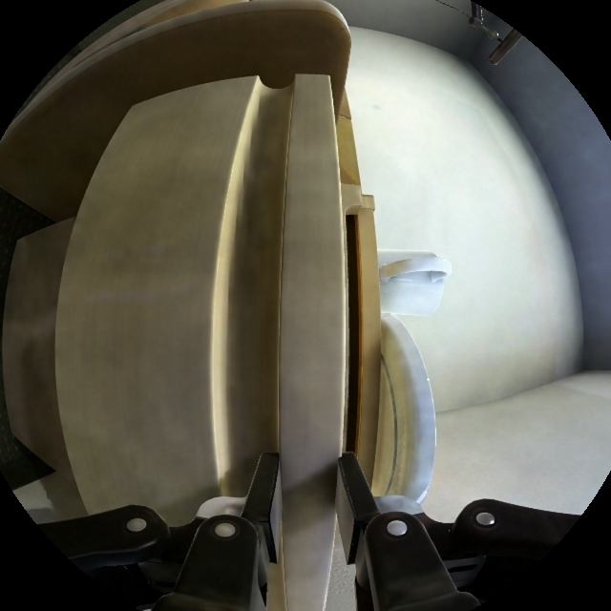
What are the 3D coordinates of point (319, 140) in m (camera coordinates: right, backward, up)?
(0.006, -0.085, 0.070)

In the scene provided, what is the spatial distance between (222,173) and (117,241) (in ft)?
0.176

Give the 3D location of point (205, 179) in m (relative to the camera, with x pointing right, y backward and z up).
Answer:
(-0.040, -0.082, 0.051)

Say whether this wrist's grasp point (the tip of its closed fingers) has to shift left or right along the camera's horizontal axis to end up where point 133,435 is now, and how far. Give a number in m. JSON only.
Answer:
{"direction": "left", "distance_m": 0.069}

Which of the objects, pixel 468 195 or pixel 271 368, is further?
pixel 468 195

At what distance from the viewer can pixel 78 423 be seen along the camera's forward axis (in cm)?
6.5

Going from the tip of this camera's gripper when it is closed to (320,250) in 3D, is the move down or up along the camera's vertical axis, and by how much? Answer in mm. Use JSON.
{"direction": "up", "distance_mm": 80}

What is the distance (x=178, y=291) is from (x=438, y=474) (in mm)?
645

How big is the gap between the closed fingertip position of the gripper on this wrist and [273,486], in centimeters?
2.7

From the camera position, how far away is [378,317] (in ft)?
0.704

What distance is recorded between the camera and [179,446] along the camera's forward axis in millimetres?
67

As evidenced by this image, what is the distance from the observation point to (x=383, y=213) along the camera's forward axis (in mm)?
1025

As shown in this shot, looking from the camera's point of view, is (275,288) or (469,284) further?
(469,284)

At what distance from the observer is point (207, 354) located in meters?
0.072

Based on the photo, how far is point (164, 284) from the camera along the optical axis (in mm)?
75

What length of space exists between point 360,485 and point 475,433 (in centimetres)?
87.4

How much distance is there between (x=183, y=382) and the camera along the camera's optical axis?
0.071 m

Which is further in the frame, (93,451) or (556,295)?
(556,295)

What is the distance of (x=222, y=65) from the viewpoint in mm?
129

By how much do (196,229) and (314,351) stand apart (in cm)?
6.0

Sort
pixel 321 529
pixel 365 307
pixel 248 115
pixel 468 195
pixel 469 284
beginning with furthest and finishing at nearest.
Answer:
pixel 468 195
pixel 469 284
pixel 365 307
pixel 248 115
pixel 321 529

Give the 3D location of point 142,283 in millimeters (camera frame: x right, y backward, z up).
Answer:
(-61, -75, 8)

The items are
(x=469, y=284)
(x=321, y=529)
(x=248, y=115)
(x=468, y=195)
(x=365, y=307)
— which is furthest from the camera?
(x=468, y=195)

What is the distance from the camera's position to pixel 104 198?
0.081 m

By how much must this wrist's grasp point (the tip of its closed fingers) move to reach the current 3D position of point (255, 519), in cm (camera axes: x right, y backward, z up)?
(-1.3, 3.5, 1.3)

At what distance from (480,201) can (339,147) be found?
3.219 feet

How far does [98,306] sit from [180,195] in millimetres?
58
